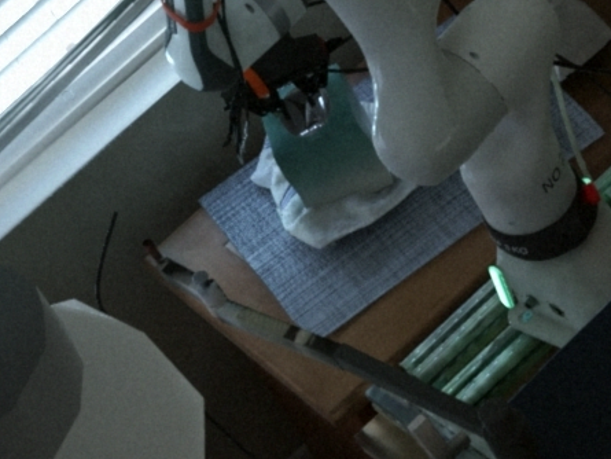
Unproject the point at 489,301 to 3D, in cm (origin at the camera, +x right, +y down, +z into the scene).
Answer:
(21.1, 8.3, 404.4)

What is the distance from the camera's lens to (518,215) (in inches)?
151.82

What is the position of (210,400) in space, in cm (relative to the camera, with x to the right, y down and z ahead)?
(-13.0, 23.4, 481.6)

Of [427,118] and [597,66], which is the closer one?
[427,118]

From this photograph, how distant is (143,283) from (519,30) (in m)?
1.037

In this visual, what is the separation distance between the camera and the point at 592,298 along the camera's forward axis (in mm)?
3882

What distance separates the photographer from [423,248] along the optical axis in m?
4.322

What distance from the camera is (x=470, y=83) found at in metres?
3.721

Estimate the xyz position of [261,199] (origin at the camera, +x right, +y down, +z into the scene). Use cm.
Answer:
(-5.6, -3.8, 448.6)

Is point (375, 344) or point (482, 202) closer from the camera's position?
point (482, 202)

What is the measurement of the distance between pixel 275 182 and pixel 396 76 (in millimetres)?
771

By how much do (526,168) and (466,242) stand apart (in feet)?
1.626

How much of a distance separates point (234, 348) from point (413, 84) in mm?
1159

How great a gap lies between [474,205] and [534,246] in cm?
45.6

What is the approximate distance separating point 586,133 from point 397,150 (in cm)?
66.9

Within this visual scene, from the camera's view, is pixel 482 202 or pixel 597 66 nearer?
pixel 482 202

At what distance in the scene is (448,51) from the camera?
374.5 cm

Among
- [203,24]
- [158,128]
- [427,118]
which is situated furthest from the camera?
[158,128]

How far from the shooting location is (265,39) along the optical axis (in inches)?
160.33

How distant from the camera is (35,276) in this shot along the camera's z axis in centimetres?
452.5

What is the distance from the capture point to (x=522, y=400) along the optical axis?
363.5cm

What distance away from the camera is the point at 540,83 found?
12.397ft

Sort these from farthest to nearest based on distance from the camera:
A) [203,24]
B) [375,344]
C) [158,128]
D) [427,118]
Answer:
[158,128], [375,344], [203,24], [427,118]
